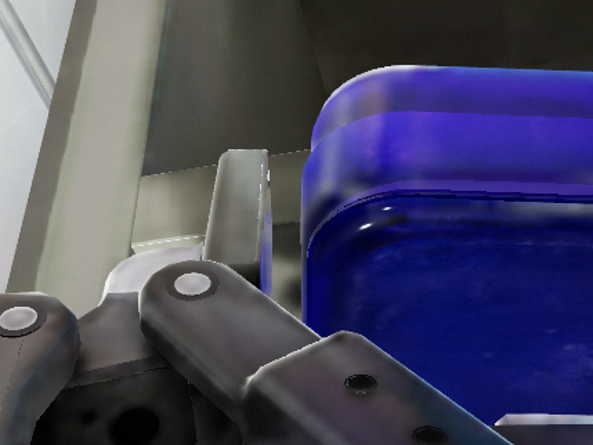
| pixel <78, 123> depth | 232 mm. |
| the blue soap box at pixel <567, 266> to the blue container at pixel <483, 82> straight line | 32 mm. |
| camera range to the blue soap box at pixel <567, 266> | 159 mm. |
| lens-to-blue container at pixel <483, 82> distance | 164 mm. |
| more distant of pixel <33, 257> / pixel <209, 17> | Pixel <209, 17>. |
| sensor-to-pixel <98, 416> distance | 112 mm. |
